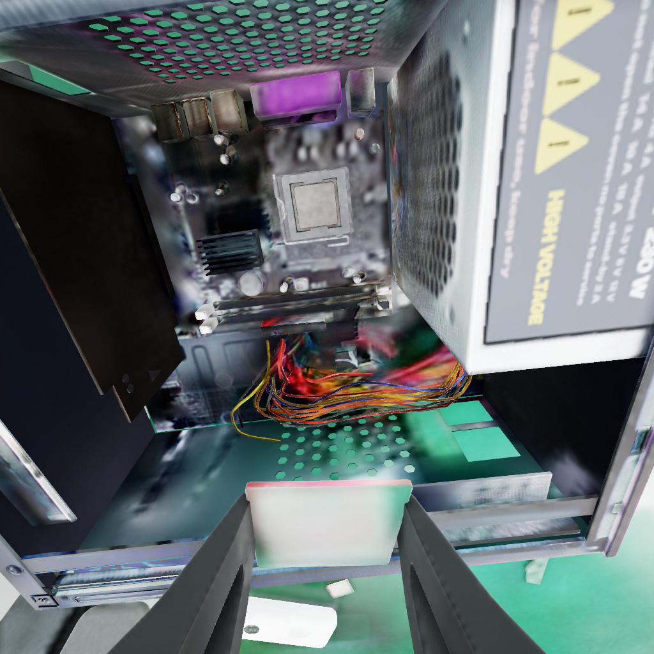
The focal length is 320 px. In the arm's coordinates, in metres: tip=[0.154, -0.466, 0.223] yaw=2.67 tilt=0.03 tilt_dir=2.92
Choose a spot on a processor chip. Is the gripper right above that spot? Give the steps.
Processor chip: pixel (310, 210)
Going straight down, the gripper lands at: (320, 295)
Offset right in the image ≈ -0.007 m
Offset up in the image ≈ 0.067 m
Image right, in the arm's axes = (cos(yaw), sin(yaw)) = (cos(2.67), sin(2.67)) = (-0.891, 0.454)
Image up, in the arm's axes = (-sin(yaw), cos(yaw)) = (-0.454, -0.891)
Move = offset right * image right + offset up * image up = -0.007 * (-0.891, 0.454) + 0.067 * (-0.454, -0.891) = (-0.024, -0.063) m
New position = tip + move = (0.154, -0.466) + (-0.024, -0.063) = (0.130, -0.529) m
Distance to move = sqrt((-0.024)^2 + (-0.063)^2) = 0.067 m
Lined up (within 0.02 m)? 0.067 >= 0.02, so no
